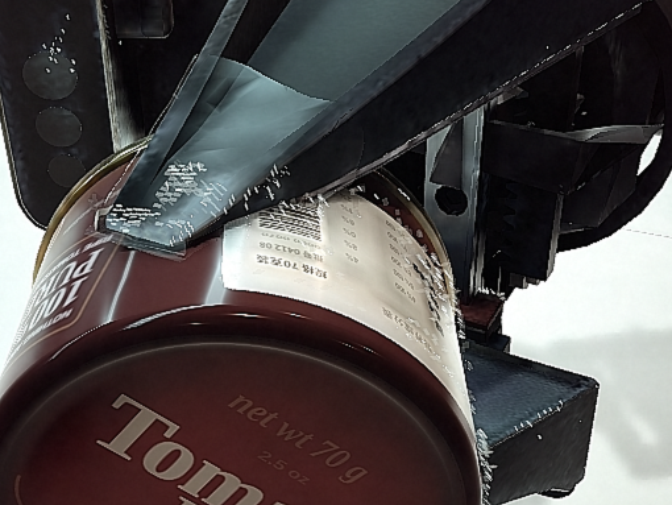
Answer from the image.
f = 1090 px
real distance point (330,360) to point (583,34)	6.1cm
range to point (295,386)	10.2cm
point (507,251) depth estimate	19.6cm
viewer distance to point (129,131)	22.2cm
